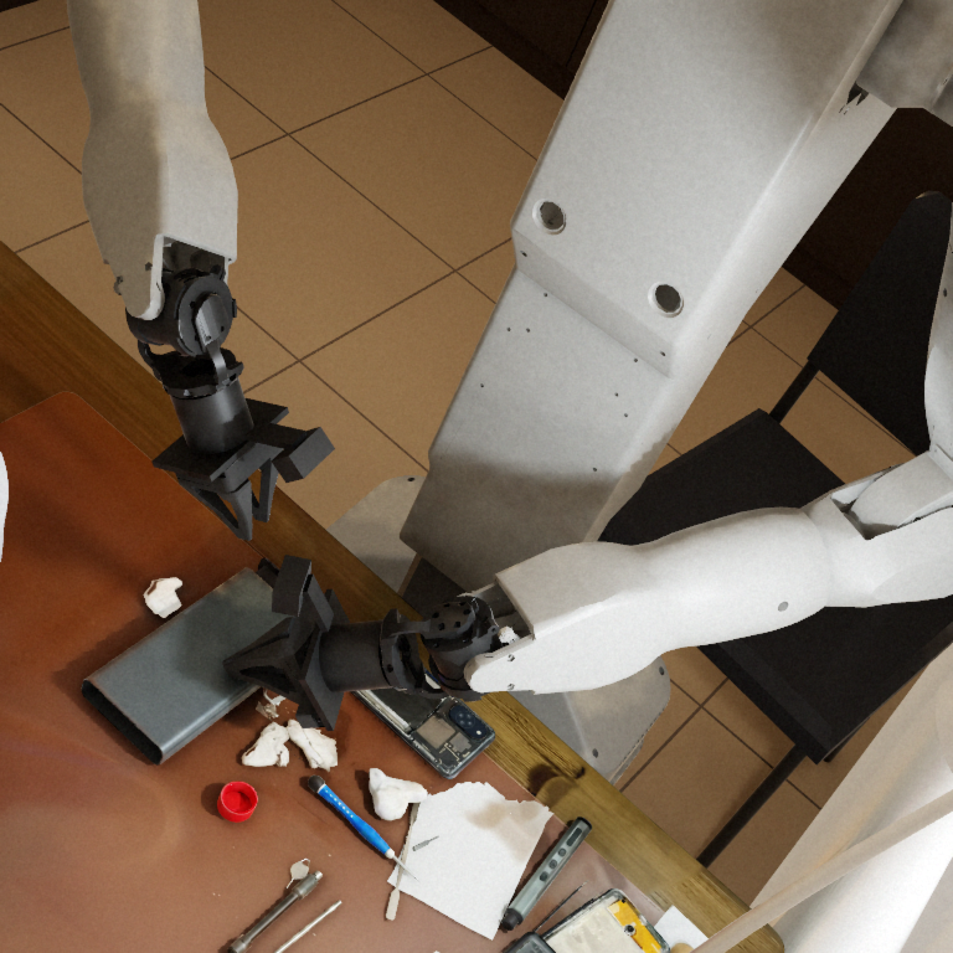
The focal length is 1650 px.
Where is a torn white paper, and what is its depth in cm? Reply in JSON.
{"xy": [492, 855], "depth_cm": 142.8}
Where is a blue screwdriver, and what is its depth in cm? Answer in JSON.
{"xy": [380, 844], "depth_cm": 138.9}
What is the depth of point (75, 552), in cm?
149.6
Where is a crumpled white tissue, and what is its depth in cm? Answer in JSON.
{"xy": [387, 807], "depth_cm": 140.6}
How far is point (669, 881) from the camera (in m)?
1.48
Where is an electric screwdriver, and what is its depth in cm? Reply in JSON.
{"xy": [547, 869], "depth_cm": 141.9}
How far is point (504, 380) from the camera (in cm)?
156.7
